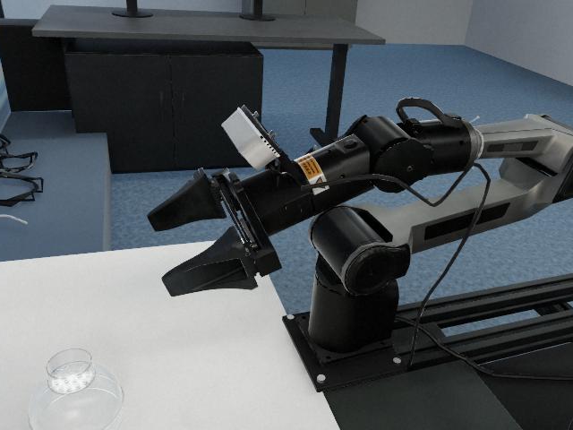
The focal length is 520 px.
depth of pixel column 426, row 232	555mm
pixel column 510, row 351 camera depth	659mm
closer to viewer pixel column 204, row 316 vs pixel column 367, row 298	pixel column 367, row 298
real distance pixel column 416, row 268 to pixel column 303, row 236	501mm
